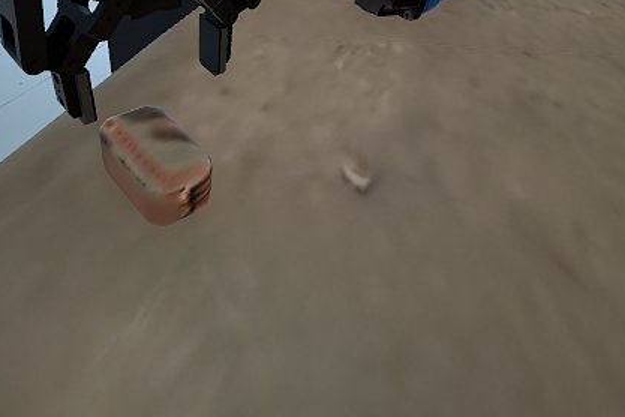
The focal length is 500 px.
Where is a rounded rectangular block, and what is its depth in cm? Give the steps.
Location: (138, 153)
Edges: (116, 115), (197, 211)
Size in the image = sqrt((197 - 116)^2 + (211 - 115)^2) = 126 px
True size: about 8.7 cm
Depth = focal length * true size / size in the image = 500 * 8.7 / 126 = 34.5 cm
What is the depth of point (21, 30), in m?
0.23
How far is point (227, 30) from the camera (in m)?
0.32
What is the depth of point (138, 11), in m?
0.27
